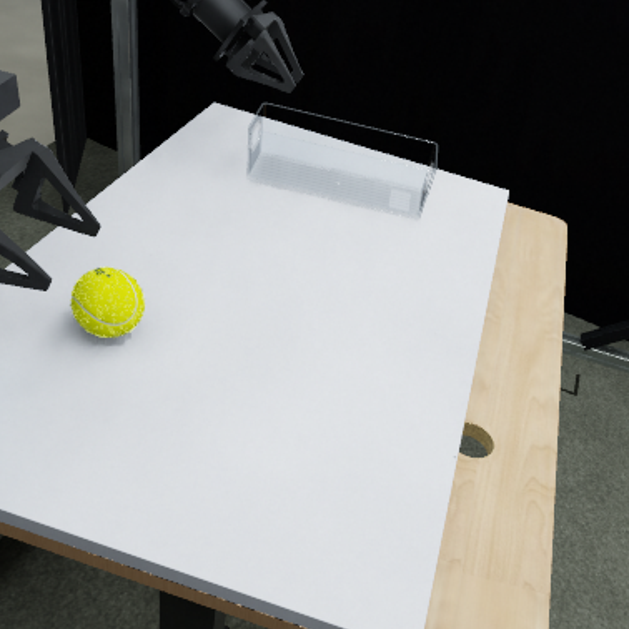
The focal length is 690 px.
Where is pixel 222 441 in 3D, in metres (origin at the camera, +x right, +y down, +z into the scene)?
(-0.080, 0.111, 0.591)

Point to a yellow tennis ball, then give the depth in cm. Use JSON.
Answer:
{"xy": [100, 293], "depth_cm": 63.4}

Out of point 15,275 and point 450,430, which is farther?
point 450,430

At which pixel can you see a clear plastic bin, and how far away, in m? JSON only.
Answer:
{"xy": [348, 173], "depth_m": 0.940}

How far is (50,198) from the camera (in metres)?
2.133

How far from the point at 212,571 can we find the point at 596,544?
1.169m

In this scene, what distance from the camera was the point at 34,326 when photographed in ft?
2.204

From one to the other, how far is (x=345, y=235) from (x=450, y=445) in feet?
1.184

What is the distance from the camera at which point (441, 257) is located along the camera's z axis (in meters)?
0.895

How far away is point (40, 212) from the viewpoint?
63.7 cm

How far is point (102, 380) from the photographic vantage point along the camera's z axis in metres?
0.629

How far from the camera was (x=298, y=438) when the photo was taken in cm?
60.7

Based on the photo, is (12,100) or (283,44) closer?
(12,100)

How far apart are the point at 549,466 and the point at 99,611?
33.26 inches

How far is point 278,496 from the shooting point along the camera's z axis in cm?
55.2

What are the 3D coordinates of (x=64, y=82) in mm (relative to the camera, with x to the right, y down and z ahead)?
(-679, -623, 1991)

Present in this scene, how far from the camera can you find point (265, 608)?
48.3 centimetres

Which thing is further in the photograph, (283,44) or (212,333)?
(283,44)

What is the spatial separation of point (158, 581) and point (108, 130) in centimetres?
214.2
